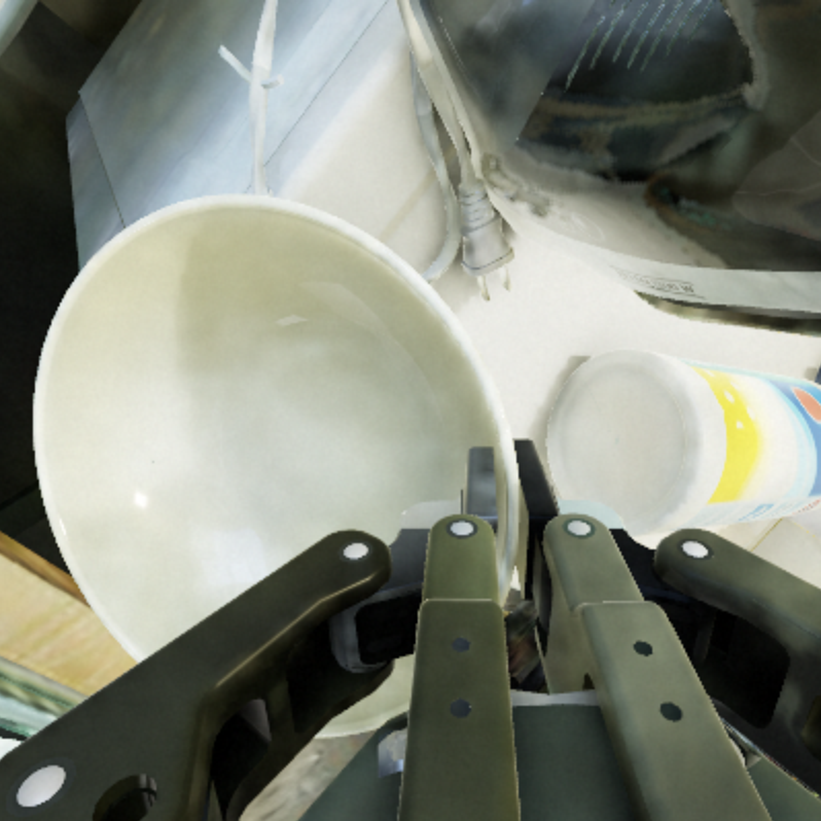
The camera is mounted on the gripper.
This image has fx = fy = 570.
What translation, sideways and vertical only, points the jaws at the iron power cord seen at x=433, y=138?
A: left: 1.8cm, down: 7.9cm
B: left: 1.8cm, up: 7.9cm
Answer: B: left: 1.8cm, up: 7.9cm
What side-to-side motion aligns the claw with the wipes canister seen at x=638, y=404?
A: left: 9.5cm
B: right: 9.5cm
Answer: B: right: 9.5cm
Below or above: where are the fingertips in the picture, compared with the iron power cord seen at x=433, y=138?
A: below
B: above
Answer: A: below
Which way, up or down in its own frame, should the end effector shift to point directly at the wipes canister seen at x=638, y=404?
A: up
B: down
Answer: B: down
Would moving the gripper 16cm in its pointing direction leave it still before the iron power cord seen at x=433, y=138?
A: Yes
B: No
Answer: B: No
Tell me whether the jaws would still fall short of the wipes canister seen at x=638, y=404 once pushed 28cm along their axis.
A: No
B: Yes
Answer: A: No
